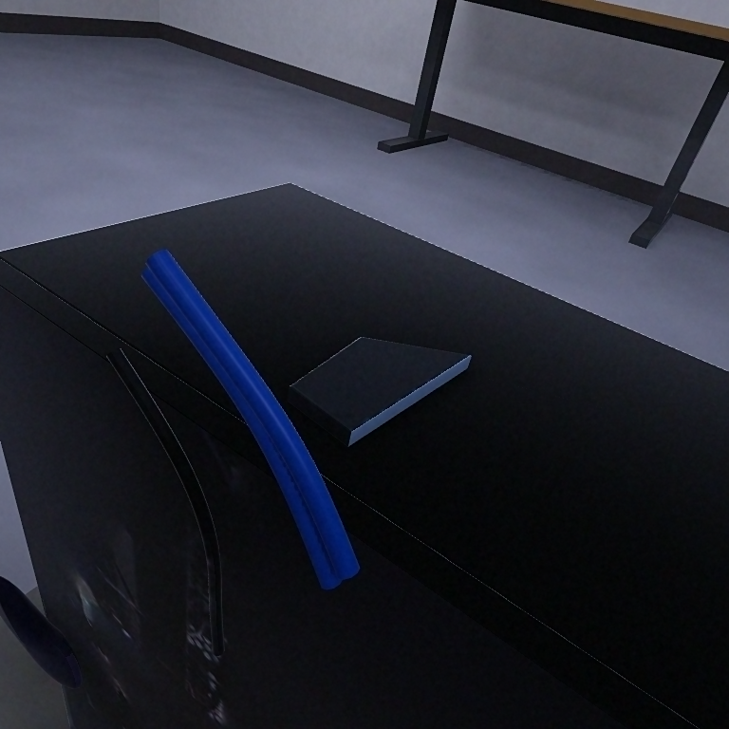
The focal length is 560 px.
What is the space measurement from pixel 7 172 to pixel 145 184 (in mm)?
372

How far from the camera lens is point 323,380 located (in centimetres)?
19.8

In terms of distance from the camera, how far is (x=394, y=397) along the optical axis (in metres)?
0.198

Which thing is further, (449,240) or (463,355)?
(449,240)

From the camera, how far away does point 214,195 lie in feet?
5.790

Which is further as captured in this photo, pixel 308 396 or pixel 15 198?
pixel 15 198

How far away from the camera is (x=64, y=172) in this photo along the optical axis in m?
1.694

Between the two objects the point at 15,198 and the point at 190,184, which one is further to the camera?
the point at 190,184

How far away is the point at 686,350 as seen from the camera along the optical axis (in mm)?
1481

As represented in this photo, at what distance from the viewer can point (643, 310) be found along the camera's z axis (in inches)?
64.51

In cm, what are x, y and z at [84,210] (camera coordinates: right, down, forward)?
(-74.9, -41.4, 151.0)

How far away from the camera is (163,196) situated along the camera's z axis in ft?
5.510

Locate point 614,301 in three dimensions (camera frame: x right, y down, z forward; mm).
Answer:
(736, -186, 1657)

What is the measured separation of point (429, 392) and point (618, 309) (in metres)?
1.573

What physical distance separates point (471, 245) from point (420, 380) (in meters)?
1.681

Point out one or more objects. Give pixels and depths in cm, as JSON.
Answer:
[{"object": "small black block", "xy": [365, 373], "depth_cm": 20.6}]

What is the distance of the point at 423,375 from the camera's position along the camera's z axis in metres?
0.212

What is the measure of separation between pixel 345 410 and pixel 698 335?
5.487 feet
